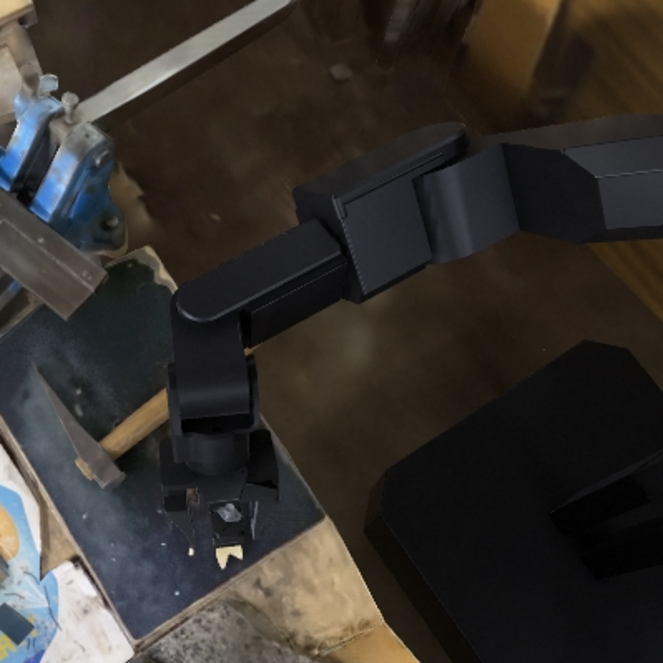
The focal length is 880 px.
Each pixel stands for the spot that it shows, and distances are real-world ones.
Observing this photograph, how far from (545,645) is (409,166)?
1.087 metres

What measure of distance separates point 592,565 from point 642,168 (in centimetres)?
107.4

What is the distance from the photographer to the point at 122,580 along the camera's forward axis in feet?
2.695

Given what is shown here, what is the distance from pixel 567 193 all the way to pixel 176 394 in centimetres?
36.2

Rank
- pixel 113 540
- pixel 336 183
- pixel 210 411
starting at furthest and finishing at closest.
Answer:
pixel 113 540 → pixel 336 183 → pixel 210 411

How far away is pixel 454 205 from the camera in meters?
0.807

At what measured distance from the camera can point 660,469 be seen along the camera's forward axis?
1246mm

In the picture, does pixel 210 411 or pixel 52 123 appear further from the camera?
pixel 52 123

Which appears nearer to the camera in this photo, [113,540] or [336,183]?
[336,183]

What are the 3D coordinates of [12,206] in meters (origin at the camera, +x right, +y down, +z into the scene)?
(-0.319, -0.124, 0.872)

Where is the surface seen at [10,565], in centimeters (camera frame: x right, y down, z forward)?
(-31.8, 23.2, 84.0)

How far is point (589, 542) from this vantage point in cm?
163.2

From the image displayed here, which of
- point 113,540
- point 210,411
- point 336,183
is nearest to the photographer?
point 210,411

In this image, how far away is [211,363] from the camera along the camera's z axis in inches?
27.81

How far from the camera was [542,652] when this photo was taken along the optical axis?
61.01 inches

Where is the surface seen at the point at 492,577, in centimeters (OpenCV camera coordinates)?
(29.0, 44.5, 158.8)

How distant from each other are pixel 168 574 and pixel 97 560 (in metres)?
0.070

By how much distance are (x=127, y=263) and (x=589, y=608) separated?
1.100 metres

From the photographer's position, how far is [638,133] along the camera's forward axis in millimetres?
712

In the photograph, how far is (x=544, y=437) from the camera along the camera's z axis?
169.6 cm

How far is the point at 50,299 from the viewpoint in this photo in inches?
33.39

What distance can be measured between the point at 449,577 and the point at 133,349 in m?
0.898
